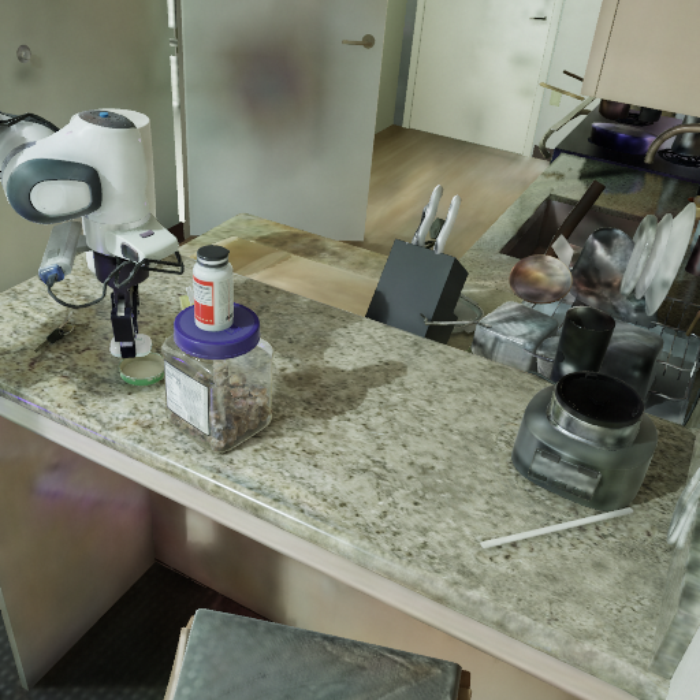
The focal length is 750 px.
[request] Let me know the depth of the thin white stick near 609,514. Give it in centimeters. Roughly is fine.
[reply] 100 centimeters
[request] Report the depth value at the clear container near 200,390. Give it in centimeters. Roughly is fine.
[reply] 99 centimeters
[request] The white bottle near 219,315: more than 70 centimeters from the lens or not?
[reply] yes
[request] Camera-to-surface at 105,613 range in centimeters? Roughly is fine.
[reply] 194 centimeters
[request] Give me the range from the camera to the surface at 574,380. Give it in centimeters. Roughly is fine.
[reply] 107 centimeters
[request] Please determine how far apart the white bottle near 219,315 and the thin white stick near 609,514 are. Give it in centimeters. Roughly is fine.
[reply] 58 centimeters
[request] Figure out whether the surface at 445,663 or the surface at 357,479 is nearer the camera.
[reply] the surface at 357,479
[request] So how far away from us is the surface at 224,662 in this picture in centimeters? Roughly is fine.
[reply] 114 centimeters
